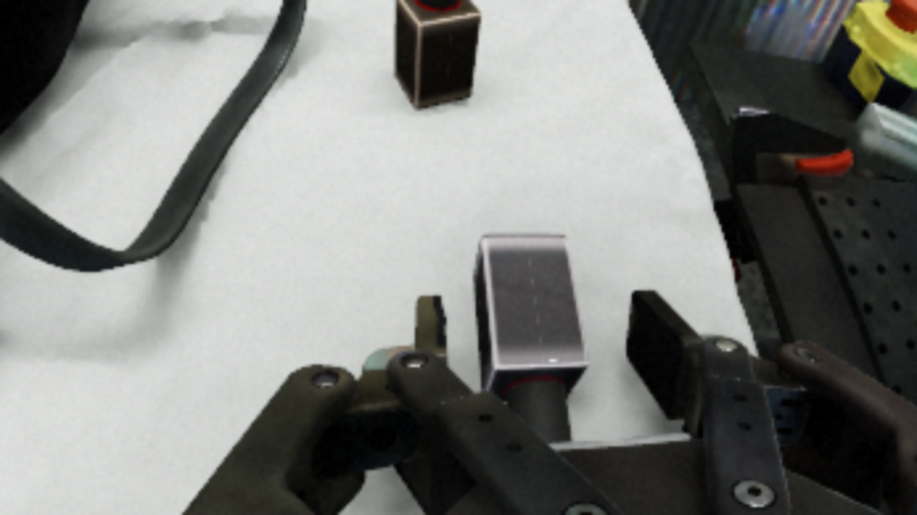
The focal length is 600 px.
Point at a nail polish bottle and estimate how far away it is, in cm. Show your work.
Position in the image: (540, 347)
Edge pixels: (475, 318), (581, 309)
Span in pixels = √((581 − 475)² + (318 − 309)²) = 106 px
Actual span ≈ 3.0 cm
Depth = focal length × actual span ÷ span in pixels = 600 × 3.0 ÷ 106 = 17.0 cm
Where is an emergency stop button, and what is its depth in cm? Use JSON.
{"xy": [883, 75], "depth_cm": 37.6}
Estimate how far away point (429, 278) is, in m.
0.199
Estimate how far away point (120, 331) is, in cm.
18.0
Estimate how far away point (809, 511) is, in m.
0.075
